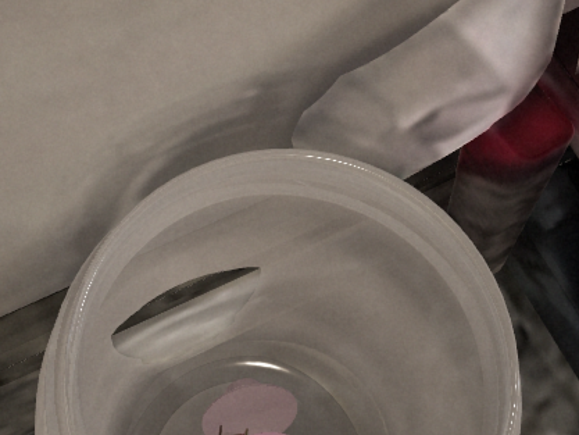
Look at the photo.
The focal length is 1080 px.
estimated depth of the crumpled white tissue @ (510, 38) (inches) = 7.9
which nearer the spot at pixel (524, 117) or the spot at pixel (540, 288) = spot at pixel (524, 117)
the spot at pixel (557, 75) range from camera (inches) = 8.4
